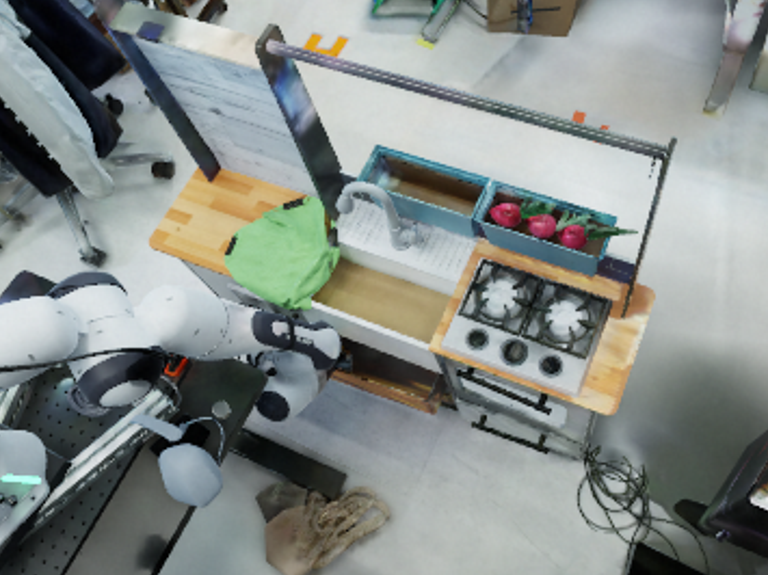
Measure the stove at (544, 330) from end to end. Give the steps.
True span ≈ 29.5 cm
Opposite edges: (460, 301), (596, 349)
Span in the image = sqrt((596 - 460)^2 + (349 - 301)^2) = 144 px
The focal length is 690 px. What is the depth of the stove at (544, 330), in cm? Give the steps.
Depth = focal length * true span / span in the image = 690 * 29.5 / 144 = 141.4 cm
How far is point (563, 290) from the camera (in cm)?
143.3
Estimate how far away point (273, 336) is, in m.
1.203
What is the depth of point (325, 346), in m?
1.334
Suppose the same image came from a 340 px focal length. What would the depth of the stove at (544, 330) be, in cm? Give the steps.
Depth = focal length * true span / span in the image = 340 * 29.5 / 144 = 69.7 cm
